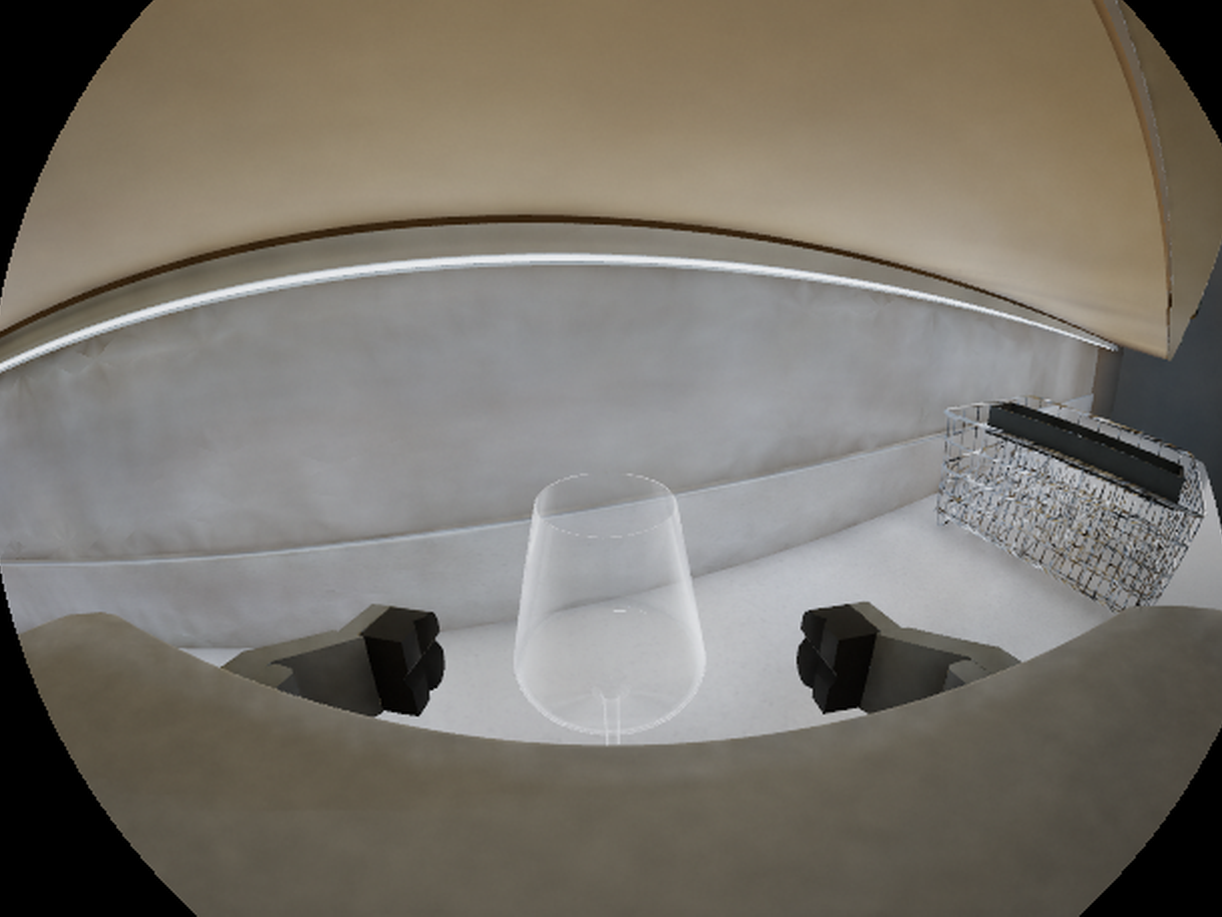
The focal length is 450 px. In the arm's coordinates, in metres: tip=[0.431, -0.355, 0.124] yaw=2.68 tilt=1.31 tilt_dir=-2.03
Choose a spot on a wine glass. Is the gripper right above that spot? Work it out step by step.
Wine glass: pixel (588, 606)
Spot straight below the gripper: (625, 889)
Error right in the picture ≈ -0.010 m
Error up in the picture ≈ 0.040 m
Picture right, in the arm's axes = (cos(yaw), sin(yaw)) = (cos(2.68), sin(2.68)) = (-0.895, 0.445)
Picture up, in the arm's axes = (-sin(yaw), cos(yaw)) = (-0.445, -0.895)
Move = error right * picture right + error up * picture up = -0.010 * (-0.895, 0.445) + 0.040 * (-0.445, -0.895) = (-0.009, -0.040) m
New position = tip + move = (0.431, -0.355) + (-0.009, -0.040) = (0.422, -0.395) m
Distance to move = sqrt((-0.009)^2 + (-0.040)^2) = 0.041 m
Lined up (within 0.02 m)? 0.041 >= 0.02, so no
